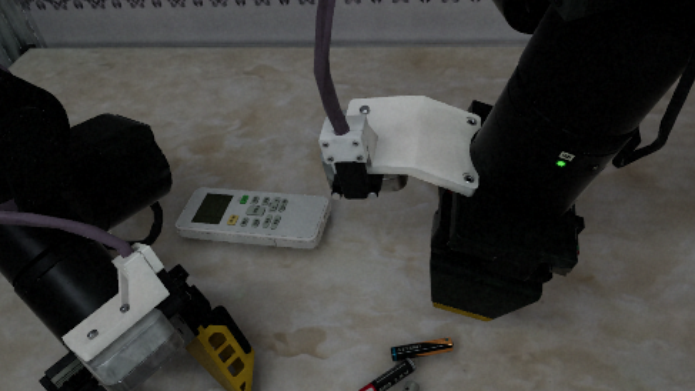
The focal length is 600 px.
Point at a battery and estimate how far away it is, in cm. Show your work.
Position in the image: (413, 351)
Edge pixels: (391, 354), (453, 343)
Span in pixels = √((453 - 391)² + (354 - 343)²) = 63 px
Real span ≈ 4.4 cm
Distance = focal length × real span / span in pixels = 600 × 4.4 / 63 = 41.9 cm
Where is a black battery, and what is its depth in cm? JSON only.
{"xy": [407, 367], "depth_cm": 40.9}
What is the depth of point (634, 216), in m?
0.49
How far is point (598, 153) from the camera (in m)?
0.25
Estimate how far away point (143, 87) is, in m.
0.73
